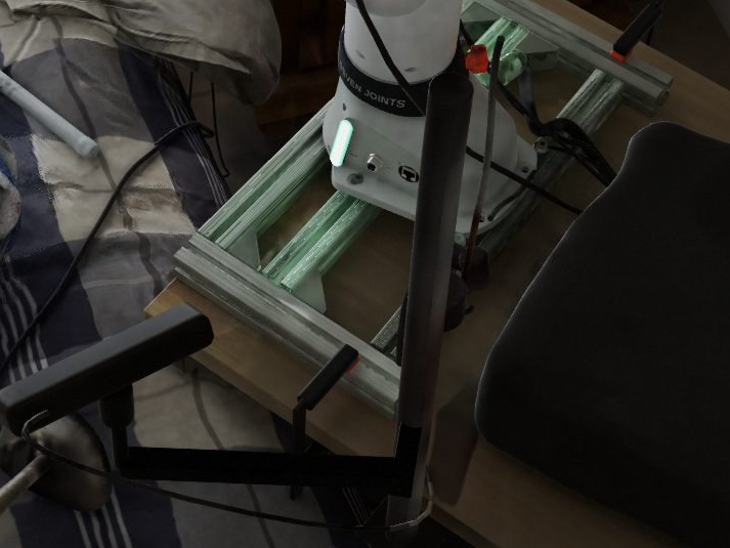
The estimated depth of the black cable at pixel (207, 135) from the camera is 2.34m.
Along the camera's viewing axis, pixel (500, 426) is 1.79m out.
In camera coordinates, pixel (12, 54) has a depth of 2.22m.
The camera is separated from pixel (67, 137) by 2.15m.
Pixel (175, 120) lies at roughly 2.28m from the camera.
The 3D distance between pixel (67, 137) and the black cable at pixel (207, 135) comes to 0.23m.
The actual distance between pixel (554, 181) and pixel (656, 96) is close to 0.15m.
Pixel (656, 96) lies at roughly 2.07m from the camera.
